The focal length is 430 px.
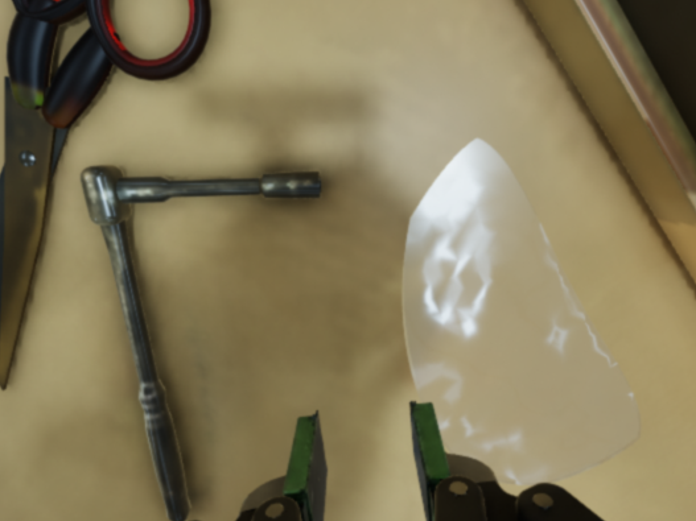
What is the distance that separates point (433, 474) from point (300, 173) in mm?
138

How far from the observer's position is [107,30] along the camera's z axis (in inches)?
7.46

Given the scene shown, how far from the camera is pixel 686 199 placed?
0.18 meters

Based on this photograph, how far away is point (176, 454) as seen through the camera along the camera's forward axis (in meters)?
0.24

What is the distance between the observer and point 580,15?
6.26 inches

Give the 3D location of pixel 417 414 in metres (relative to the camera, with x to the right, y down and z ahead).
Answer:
(0.023, 0.051, 0.141)

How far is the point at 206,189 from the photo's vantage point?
203mm

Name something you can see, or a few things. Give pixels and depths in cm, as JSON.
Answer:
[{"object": "clear plastic sheet", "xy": [494, 393], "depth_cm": 22.6}, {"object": "silver socket wrench", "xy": [118, 191], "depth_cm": 20.1}]

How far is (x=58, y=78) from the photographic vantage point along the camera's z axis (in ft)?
0.64

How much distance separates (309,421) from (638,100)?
17.3 cm

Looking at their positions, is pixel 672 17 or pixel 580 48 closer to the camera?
pixel 672 17

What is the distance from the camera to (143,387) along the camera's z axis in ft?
0.76

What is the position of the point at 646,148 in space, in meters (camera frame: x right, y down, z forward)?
(0.127, -0.048, 0.178)

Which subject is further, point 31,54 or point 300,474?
point 31,54

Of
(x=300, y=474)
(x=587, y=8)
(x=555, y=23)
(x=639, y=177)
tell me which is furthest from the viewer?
(x=639, y=177)

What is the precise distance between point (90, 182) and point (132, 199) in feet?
0.06

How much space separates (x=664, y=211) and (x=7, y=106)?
1.004 feet

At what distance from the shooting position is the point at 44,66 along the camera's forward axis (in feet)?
0.64
